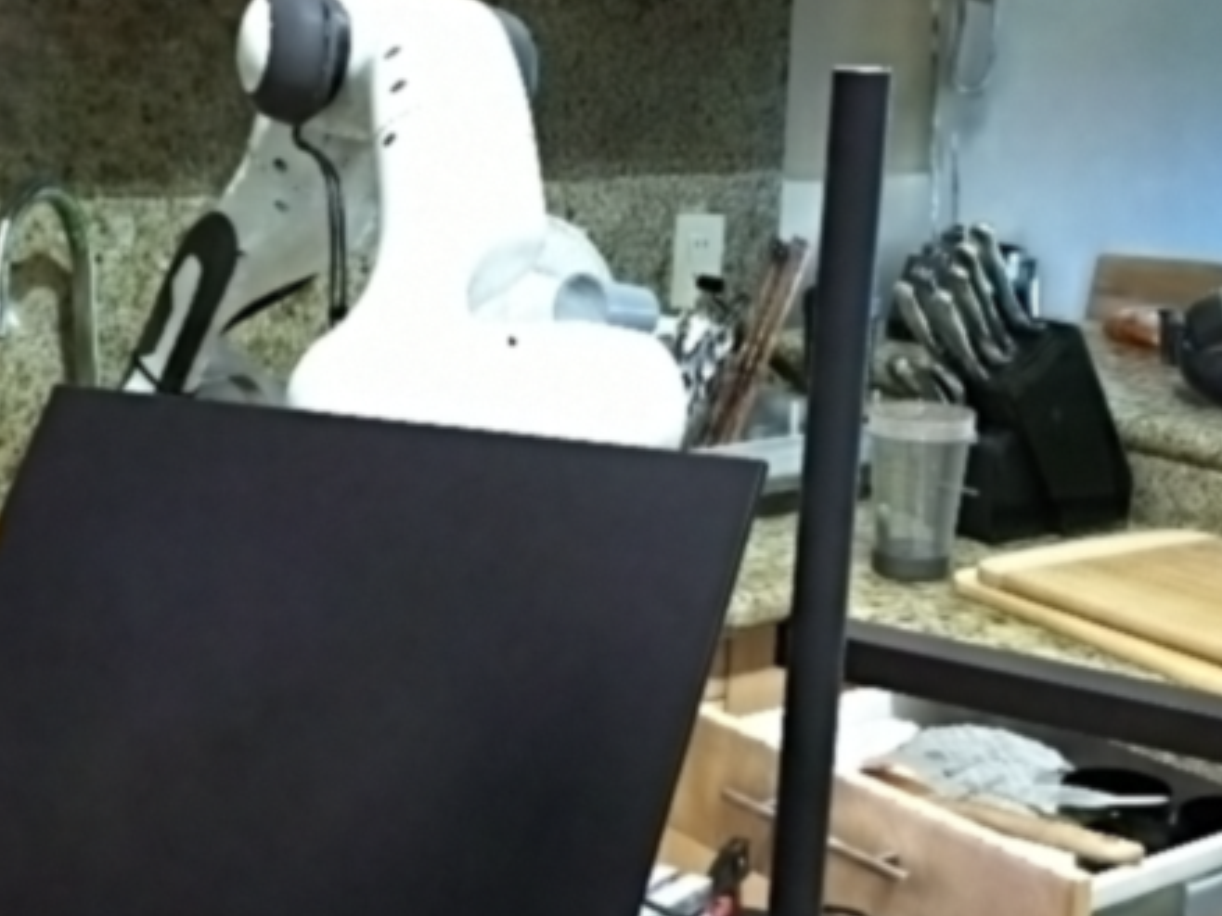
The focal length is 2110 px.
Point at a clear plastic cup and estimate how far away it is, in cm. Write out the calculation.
Position in the image: (917, 438)
Endpoints: (921, 400), (921, 581)
Apparent span = 581 − 400 = 181 px
Physical span ≈ 17.8 cm
Distance from the camera = focal length × physical span ÷ apparent span = 2110 × 17.8 ÷ 181 = 207.5 cm
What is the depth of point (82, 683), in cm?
110.3
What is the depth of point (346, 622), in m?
1.068
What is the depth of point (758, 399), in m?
2.453
